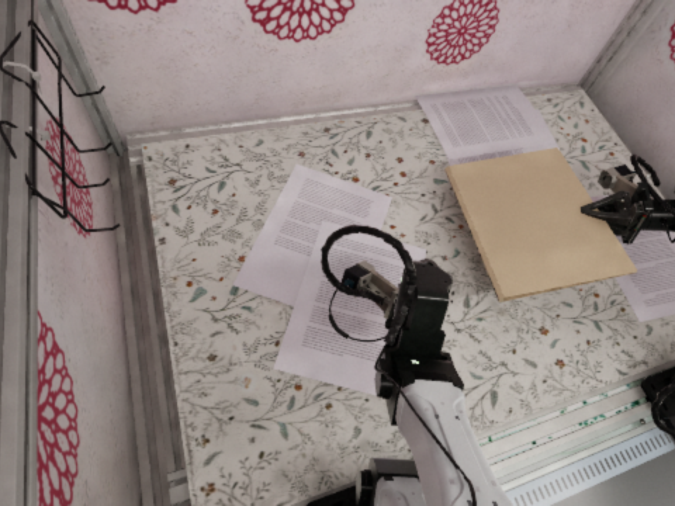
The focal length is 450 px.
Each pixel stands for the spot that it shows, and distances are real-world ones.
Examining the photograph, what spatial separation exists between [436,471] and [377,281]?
0.324 m

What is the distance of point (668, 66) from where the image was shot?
3.270 ft

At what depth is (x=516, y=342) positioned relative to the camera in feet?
2.602

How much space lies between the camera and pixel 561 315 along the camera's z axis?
2.719 ft

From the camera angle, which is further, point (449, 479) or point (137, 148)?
point (137, 148)

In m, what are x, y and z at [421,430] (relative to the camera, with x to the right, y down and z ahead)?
(0.075, 0.158, 0.395)

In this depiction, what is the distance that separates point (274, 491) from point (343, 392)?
0.552 ft

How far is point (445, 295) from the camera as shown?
482 millimetres

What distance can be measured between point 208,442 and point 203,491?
0.063m

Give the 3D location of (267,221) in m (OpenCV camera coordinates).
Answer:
(-0.129, -0.060, 0.863)

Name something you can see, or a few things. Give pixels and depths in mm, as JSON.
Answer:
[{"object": "white printed paper", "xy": [293, 229], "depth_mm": 860}, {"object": "beige folder", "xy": [556, 246], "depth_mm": 752}]

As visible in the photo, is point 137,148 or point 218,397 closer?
point 218,397

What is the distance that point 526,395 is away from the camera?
746mm

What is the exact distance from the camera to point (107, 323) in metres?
0.704

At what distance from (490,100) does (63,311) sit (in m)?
1.004

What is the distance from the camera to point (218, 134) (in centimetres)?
97.4

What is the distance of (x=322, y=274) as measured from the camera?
81.8 cm

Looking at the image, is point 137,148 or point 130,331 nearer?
point 130,331
